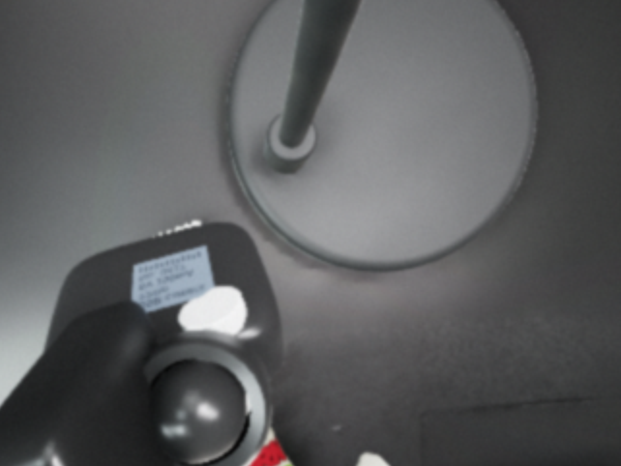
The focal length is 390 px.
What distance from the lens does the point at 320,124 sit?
0.667 ft

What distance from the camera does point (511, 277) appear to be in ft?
0.795

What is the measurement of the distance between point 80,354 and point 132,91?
0.665 ft

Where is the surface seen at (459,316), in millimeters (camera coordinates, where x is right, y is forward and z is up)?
(82, 235, -51)

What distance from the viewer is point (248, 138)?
0.644ft

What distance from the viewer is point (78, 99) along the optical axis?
203 mm

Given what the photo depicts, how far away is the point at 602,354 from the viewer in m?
0.250

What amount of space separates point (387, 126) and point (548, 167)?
10.5 centimetres

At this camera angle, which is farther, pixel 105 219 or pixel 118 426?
pixel 105 219

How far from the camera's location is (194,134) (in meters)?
0.213

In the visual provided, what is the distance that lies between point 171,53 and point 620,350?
1.018 ft

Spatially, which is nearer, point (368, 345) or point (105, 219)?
point (105, 219)

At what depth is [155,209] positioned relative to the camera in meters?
0.207

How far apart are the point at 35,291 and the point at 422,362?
223mm

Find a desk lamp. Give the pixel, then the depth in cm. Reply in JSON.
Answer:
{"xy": [360, 51], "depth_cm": 20.9}

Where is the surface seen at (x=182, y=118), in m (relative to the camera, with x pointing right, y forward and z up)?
(-0.073, 0.213, 0.060)

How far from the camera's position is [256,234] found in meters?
0.216
